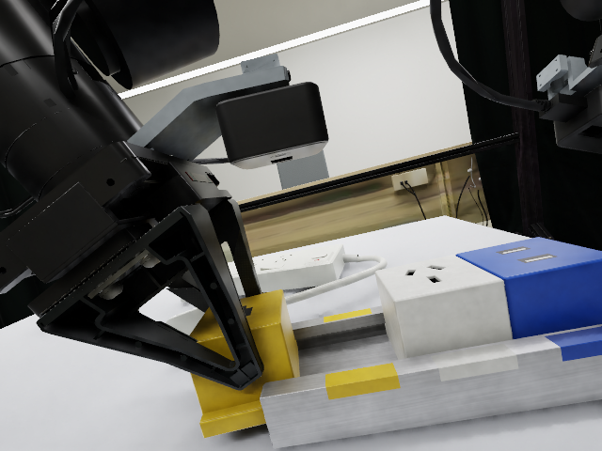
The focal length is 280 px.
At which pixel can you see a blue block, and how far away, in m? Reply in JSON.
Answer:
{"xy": [544, 297], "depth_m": 0.115}

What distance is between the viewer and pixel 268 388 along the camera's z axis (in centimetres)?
12.3

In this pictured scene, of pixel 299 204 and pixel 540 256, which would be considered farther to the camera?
pixel 299 204

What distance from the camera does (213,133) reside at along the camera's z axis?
0.146m

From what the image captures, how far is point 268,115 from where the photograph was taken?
4.12 inches

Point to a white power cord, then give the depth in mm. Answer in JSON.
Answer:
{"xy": [325, 288], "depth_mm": 242}

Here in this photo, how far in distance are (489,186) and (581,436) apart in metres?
1.371

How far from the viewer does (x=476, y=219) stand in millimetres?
1541

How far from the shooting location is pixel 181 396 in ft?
0.577

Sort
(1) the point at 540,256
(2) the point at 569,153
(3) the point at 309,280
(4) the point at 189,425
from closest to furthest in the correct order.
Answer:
(1) the point at 540,256, (4) the point at 189,425, (3) the point at 309,280, (2) the point at 569,153

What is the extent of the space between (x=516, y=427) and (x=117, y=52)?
0.243m

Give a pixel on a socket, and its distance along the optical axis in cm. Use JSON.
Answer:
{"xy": [448, 316], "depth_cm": 11.8}

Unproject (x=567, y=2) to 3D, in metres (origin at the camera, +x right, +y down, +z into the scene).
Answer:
(0.190, -0.159, 0.198)

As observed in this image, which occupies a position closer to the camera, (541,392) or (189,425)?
(541,392)

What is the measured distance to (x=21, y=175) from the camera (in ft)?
0.361

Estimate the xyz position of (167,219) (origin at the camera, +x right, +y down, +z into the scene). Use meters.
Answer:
(-0.045, -0.002, 0.094)

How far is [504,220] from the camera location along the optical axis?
4.077 ft

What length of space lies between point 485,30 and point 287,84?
1.504 m

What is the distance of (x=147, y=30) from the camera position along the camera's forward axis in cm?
13.7

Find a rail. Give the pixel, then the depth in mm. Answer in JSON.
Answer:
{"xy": [342, 394], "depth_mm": 116}

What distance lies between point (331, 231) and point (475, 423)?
4.989 ft
